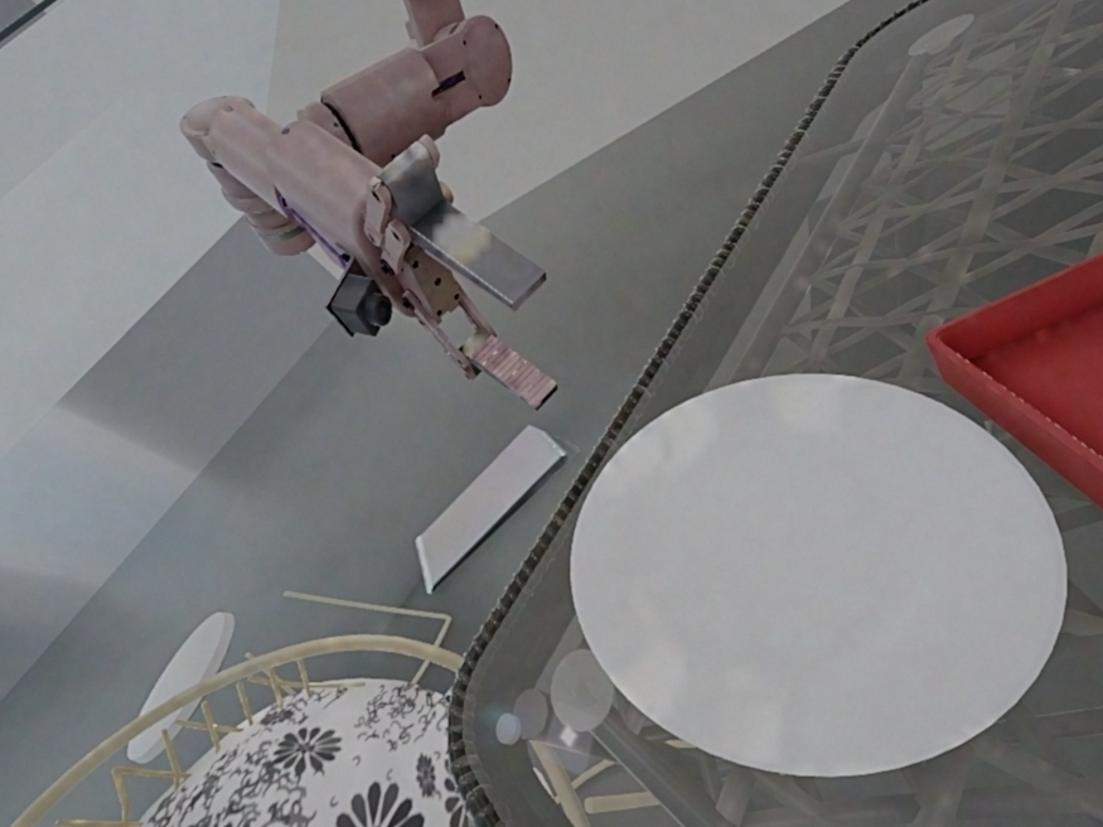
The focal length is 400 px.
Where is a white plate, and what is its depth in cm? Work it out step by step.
Location: (889, 550)
Opposite edges: (818, 374), (818, 775)
Span in the image = 775 − 374 = 401 px
Real span ≈ 14.3 cm
Distance from the camera = focal length × real span ÷ span in the image = 400 × 14.3 ÷ 401 = 14.3 cm
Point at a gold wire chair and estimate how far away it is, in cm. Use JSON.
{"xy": [237, 672], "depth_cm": 40.6}
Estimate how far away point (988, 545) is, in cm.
11.3
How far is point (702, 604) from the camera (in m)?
0.159
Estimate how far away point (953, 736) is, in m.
0.096
